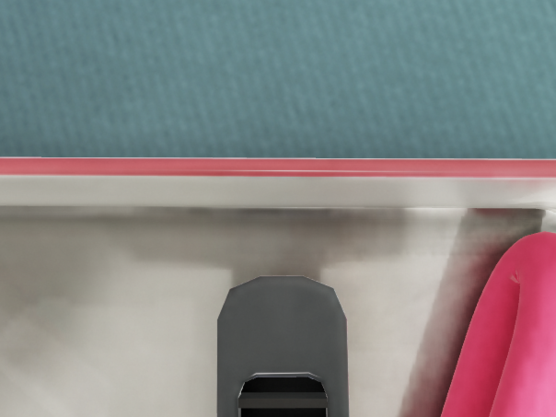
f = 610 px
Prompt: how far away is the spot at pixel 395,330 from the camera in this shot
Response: 14.9 cm.

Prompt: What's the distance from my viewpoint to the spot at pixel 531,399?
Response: 11.4 cm.

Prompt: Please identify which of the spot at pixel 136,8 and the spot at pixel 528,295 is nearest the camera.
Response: The spot at pixel 528,295.

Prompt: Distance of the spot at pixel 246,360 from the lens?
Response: 9.6 cm.

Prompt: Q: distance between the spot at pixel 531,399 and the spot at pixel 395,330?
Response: 4.0 cm.

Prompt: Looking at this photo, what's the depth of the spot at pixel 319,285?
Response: 9.8 cm.

